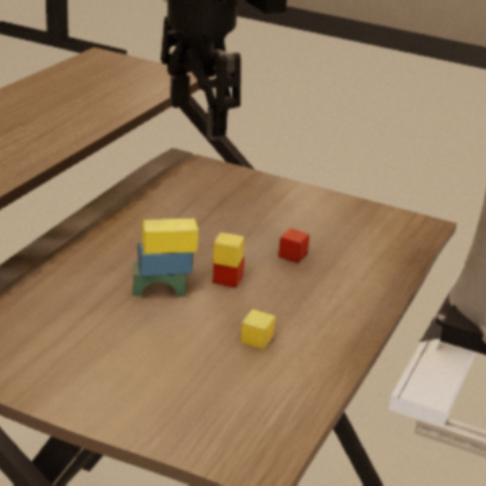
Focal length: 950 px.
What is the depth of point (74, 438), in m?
0.893
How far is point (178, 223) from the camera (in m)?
1.085
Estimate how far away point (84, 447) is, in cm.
89.4
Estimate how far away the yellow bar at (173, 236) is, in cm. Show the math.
Actual span ≈ 6.3 cm
Edges: (141, 236), (198, 236)
Span in the image = 198 - 141 = 57 px
Depth = focal length × actual span / span in the image = 950 × 6.3 / 57 = 105.0 cm
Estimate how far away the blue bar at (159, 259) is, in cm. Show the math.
Actual span ≈ 6.3 cm
Edges: (138, 259), (192, 259)
Span in the image = 192 - 138 = 54 px
Depth = focal length × actual span / span in the image = 950 × 6.3 / 54 = 110.8 cm
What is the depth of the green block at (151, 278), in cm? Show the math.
Actual span ≈ 6.0 cm
Edges: (133, 278), (186, 280)
Span in the image = √((186 - 133)² + (280 - 278)²) = 53 px
Depth = focal length × actual span / span in the image = 950 × 6.0 / 53 = 107.5 cm
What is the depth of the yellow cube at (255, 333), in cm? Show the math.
Actual span ≈ 4.1 cm
Edges: (252, 346), (262, 311)
Span in the image = √((262 - 252)² + (346 - 311)²) = 36 px
Depth = focal length × actual span / span in the image = 950 × 4.1 / 36 = 108.2 cm
